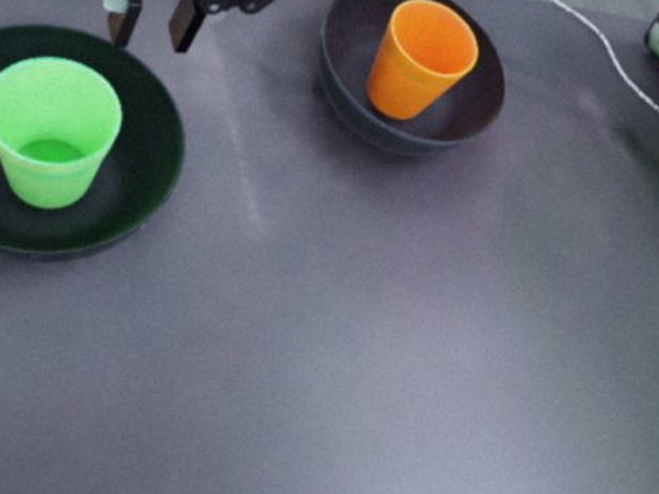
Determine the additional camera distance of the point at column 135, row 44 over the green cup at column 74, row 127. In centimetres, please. 8.0
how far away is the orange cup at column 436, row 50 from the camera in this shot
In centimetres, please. 64.9
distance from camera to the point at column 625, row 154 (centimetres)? 75.5
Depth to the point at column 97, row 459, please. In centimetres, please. 47.7
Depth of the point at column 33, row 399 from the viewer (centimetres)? 47.9
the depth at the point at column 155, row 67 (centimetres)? 60.6
